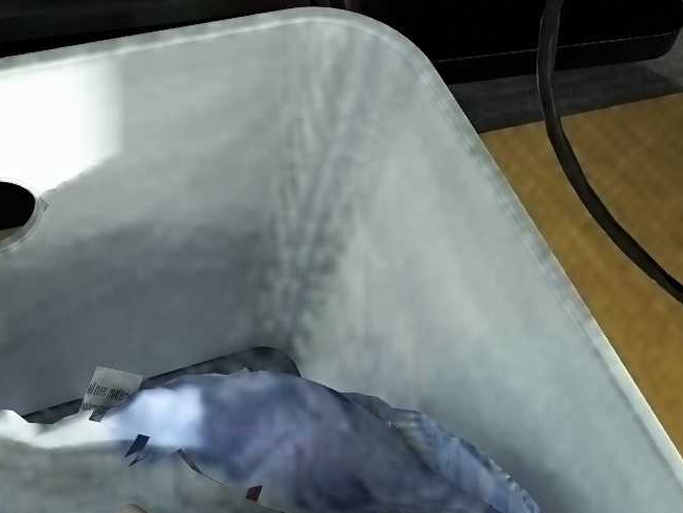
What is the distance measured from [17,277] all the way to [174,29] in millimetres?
90

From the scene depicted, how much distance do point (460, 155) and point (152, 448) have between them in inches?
3.93

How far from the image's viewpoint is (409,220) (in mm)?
318

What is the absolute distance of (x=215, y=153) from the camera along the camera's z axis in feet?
1.069

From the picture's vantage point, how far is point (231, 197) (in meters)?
0.345

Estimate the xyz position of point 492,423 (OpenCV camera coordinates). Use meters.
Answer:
(0.038, 0.042, 0.302)

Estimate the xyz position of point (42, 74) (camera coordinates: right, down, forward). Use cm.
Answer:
(-6.9, -4.2, 27.8)

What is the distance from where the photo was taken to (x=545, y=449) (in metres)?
0.281

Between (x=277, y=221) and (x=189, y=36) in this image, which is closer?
(x=189, y=36)

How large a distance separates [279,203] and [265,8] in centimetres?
17.6

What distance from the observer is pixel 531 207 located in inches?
19.20

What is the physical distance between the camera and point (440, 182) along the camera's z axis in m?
0.298

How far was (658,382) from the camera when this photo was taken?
1.468ft

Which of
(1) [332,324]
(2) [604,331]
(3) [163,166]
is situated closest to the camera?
(3) [163,166]

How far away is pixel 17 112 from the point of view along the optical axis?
0.284 m

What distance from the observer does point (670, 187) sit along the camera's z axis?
50.7cm

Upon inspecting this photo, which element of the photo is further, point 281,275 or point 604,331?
point 604,331

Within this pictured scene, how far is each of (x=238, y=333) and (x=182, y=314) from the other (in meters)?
0.030

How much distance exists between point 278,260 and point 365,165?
61mm

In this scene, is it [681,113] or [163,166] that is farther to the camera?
[681,113]

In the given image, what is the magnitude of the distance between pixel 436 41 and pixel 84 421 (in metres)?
0.298

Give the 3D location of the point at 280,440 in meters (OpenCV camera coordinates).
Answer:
(-0.014, 0.042, 0.271)

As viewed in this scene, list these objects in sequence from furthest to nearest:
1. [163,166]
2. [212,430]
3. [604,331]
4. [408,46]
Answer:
1. [604,331]
2. [163,166]
3. [408,46]
4. [212,430]
